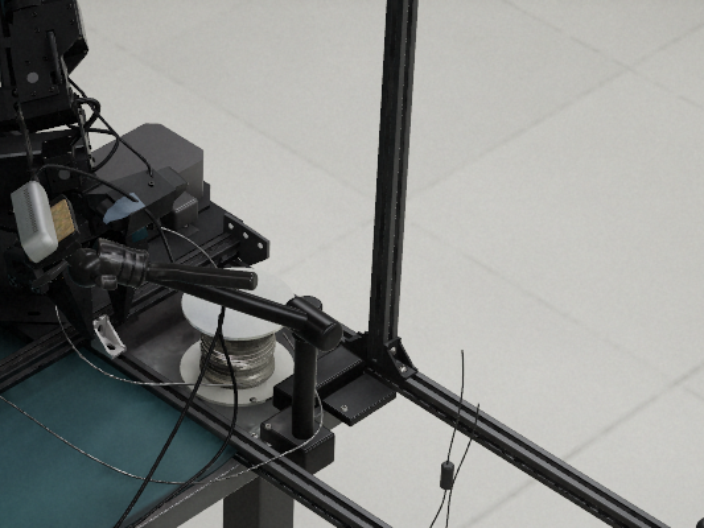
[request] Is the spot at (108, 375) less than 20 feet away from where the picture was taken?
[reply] yes
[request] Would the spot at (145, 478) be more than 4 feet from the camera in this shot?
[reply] yes
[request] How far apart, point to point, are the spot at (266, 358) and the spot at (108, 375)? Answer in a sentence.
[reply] The real-world distance between the spot at (266, 358) and the spot at (108, 375) is approximately 0.5 feet.
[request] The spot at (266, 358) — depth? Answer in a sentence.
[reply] The camera sees the spot at (266, 358) at a depth of 10.3 feet.
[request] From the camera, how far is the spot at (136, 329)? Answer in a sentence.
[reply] The distance from the camera to the spot at (136, 329) is 10.5 feet.
